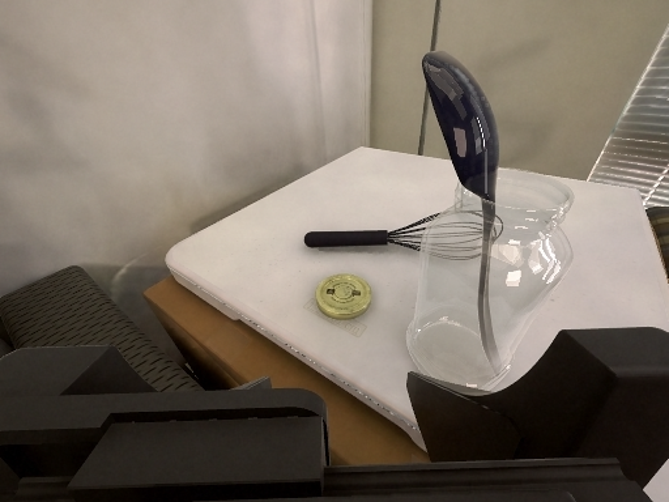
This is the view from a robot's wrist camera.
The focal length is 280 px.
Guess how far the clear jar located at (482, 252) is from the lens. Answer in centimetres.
roughly 15.8 centimetres
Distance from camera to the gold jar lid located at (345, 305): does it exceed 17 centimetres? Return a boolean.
true
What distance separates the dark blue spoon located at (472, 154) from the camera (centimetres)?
roughly 14.9 centimetres
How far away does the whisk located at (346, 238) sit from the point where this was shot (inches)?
roughly 15.4 inches
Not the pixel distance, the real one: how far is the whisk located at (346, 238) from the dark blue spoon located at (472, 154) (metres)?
roughly 0.250 metres
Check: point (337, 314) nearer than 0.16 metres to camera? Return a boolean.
false
